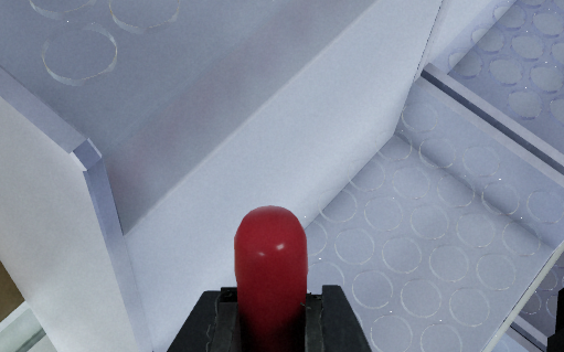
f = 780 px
Let me know the depth of the spot at pixel <56, 188>. Answer: 6.2 in
Figure out whether the spot at pixel <60, 131> or the spot at pixel <405, 146> is nearer the camera. Answer: the spot at pixel <60, 131>
How much distance separates the camera from the spot at pixel <363, 257>? Answer: 11.8 in
Need depth of the spot at pixel <366, 273> from the camera. Answer: 11.7 in
Are the camera and the spot at pixel <17, 183> separated by more than 14 in? Answer yes or no. Answer: no
Need depth of the spot at pixel <314, 93> from the camera. Answer: 8.2 in
Please compute the straight-line distance between the spot at pixel <60, 131> and the spot at pixel <56, 188>. Answer: 1.0 in
